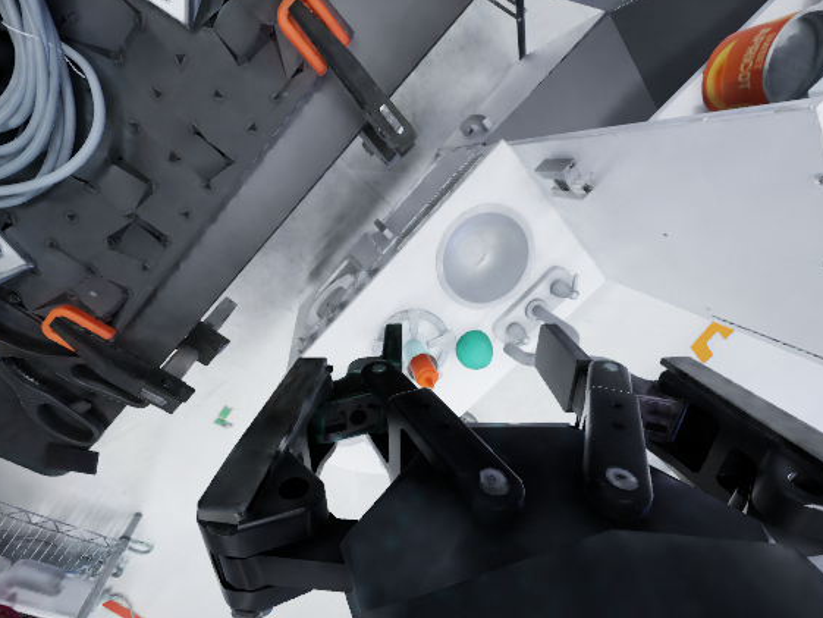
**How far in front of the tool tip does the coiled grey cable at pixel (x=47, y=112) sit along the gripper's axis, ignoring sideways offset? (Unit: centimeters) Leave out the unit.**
9.8

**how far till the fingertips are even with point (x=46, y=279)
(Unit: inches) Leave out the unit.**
4.3

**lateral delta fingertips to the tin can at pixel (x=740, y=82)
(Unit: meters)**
0.250 to the right

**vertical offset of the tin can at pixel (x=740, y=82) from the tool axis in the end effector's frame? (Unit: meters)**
0.128 up

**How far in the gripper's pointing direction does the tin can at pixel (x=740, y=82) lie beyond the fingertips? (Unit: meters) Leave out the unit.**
0.220

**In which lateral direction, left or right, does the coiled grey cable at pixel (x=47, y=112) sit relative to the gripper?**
left

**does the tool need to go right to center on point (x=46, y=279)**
no

